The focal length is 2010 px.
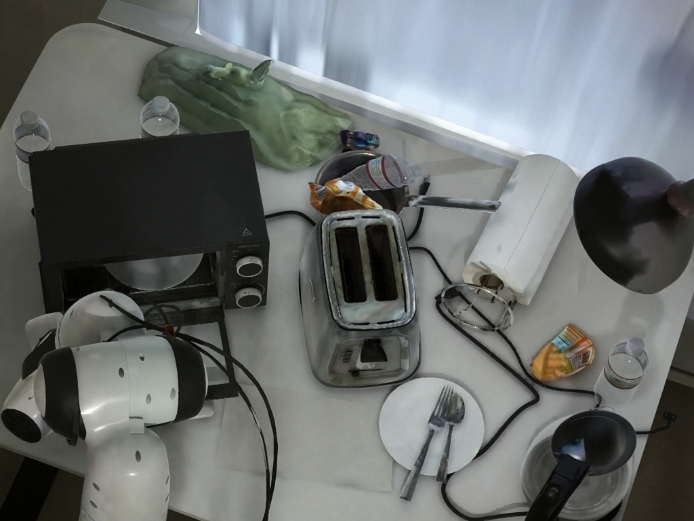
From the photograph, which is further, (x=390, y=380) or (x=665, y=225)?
(x=390, y=380)

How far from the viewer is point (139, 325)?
257.1 centimetres

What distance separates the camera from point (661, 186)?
277.7cm

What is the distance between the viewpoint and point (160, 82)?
346.3cm

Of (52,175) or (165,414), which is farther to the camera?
(52,175)

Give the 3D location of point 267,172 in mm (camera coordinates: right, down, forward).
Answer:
(-136, -150, 3447)

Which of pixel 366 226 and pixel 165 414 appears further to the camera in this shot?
pixel 366 226

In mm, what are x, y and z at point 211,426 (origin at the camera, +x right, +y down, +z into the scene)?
(-217, 265, 3222)

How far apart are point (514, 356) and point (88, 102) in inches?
33.75

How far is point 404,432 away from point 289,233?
40.4 centimetres

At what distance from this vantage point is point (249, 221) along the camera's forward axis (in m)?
3.169

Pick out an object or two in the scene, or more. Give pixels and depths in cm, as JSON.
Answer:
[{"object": "floor lamp", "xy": [652, 236], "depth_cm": 275.7}, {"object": "silver toaster", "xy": [366, 283], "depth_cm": 316.3}, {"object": "glass kettle", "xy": [579, 473], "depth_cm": 301.3}]

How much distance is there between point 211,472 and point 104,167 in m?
0.511

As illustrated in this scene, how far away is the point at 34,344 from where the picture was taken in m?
3.020

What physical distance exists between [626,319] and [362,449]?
511mm

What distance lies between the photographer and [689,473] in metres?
4.067

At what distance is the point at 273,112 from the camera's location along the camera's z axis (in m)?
3.454

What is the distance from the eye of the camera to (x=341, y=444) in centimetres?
322.6
